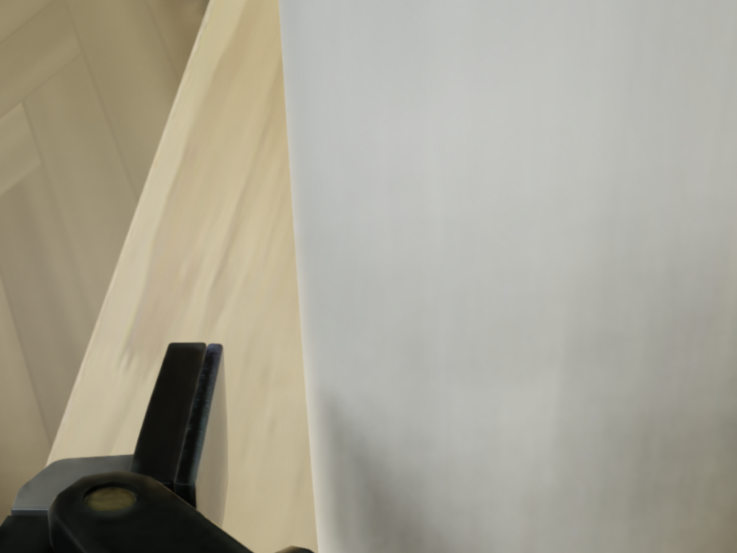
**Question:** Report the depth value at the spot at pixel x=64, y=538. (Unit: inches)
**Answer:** 4.2 inches.

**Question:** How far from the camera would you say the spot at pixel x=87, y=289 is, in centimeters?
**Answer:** 121.0 centimeters.

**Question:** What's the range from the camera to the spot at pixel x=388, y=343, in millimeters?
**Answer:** 149 millimeters.

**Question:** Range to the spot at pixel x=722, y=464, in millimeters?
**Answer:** 147 millimeters.

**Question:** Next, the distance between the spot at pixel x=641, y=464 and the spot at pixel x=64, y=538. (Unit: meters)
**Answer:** 0.071 meters.

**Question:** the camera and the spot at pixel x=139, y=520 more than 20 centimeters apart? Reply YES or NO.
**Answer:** NO.

